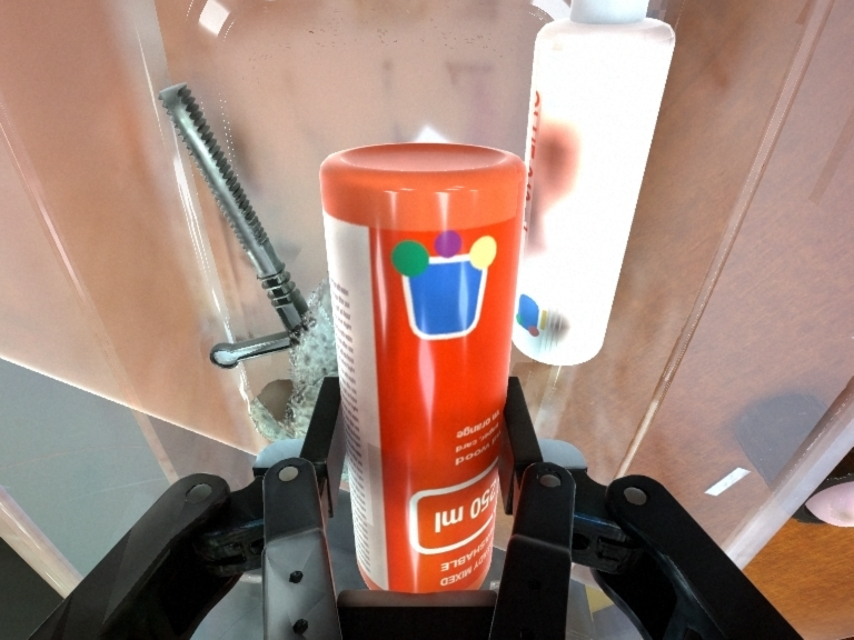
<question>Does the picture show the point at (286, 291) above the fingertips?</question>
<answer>Yes.</answer>
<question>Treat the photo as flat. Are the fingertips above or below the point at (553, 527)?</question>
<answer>In the photo, the fingertips are above the point at (553, 527).</answer>
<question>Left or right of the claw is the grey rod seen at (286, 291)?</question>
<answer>For alignment with the grey rod seen at (286, 291), the direction of travel is left.</answer>
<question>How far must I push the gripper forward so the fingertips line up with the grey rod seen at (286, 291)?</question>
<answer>The along-axis distance from the fingertips to the grey rod seen at (286, 291) works out to 4.0 in.</answer>
